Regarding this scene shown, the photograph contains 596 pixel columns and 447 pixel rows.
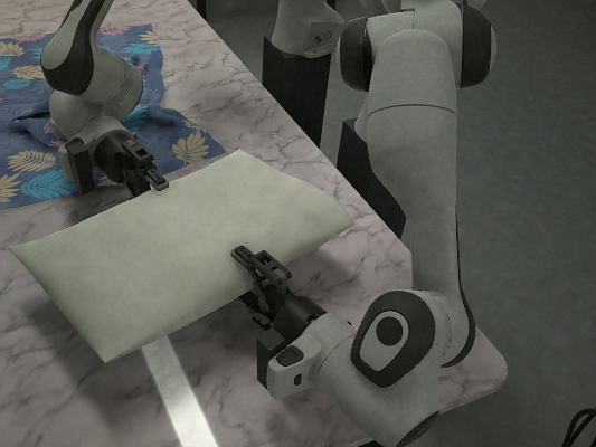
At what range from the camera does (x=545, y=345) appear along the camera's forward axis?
5.915ft

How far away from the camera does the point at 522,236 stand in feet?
7.097

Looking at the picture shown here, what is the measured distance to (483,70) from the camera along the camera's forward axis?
76.5 cm

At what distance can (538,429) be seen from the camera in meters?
1.593

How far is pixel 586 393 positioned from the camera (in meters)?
1.688

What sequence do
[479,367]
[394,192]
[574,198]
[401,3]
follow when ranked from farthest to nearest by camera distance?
[574,198] → [479,367] → [401,3] → [394,192]

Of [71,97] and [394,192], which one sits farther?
[71,97]

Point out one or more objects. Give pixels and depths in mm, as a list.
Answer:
- white pillow (159, 260): 784 mm

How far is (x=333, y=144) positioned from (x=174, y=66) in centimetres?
117.2

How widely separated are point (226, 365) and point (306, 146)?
1.820ft

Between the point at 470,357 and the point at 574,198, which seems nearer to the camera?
the point at 470,357

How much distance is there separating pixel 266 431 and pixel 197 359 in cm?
14.9

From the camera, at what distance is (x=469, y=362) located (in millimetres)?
858

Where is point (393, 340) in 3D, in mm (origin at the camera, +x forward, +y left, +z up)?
(635, -106, -130)

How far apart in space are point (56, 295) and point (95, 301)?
0.211 ft

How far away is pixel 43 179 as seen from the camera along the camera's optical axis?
1.071m

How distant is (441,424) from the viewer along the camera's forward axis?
1584 mm

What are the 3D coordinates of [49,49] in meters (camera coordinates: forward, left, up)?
(0.926, 0.400, 0.280)
